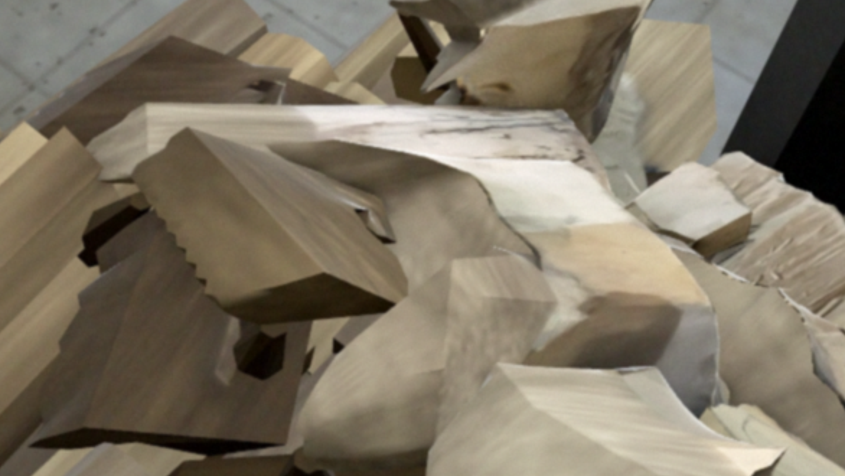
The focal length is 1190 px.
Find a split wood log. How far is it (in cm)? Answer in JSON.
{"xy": [587, 0], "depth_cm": 127.0}
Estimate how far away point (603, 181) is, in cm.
127.6
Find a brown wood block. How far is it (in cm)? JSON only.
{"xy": [307, 235], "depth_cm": 103.0}
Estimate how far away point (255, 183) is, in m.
1.111
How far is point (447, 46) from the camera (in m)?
1.360
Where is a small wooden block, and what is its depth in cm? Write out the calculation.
Location: (682, 198)
Edges: (662, 178), (723, 249)
Apparent span = √((723 - 662)² + (249 - 178)²) = 94 px
True span ≈ 9.2 cm
Depth = focal length · true span / apparent span = 1190 · 9.2 / 94 = 116.5 cm
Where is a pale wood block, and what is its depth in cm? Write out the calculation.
Location: (505, 470)
Edges: (428, 453), (778, 463)
Apparent span = √((778 - 428)² + (463 - 453)²) = 350 px
True span ≈ 22.6 cm
Depth = focal length · true span / apparent span = 1190 · 22.6 / 350 = 76.8 cm
